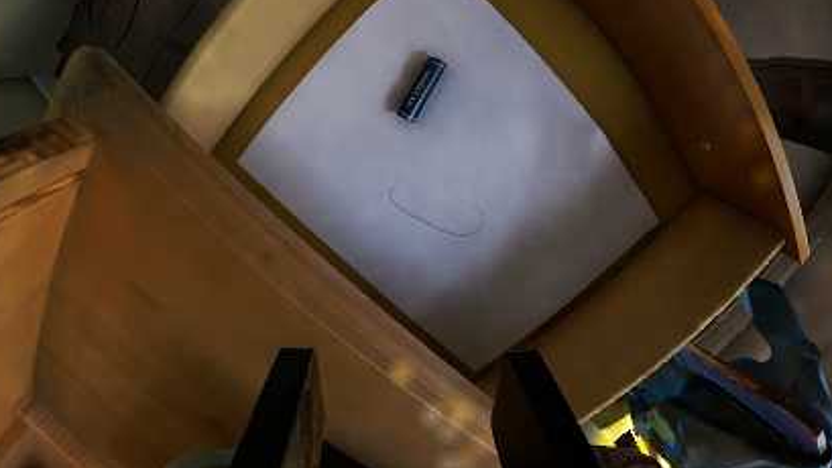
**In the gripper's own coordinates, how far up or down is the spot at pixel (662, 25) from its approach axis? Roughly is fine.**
up by 12 cm

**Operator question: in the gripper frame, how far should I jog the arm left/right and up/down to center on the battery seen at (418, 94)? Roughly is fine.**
right by 1 cm, then up by 6 cm

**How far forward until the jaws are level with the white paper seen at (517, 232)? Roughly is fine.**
22 cm

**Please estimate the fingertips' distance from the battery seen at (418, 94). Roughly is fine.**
21 cm

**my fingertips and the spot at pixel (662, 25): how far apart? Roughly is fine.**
23 cm

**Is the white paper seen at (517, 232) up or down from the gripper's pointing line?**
down

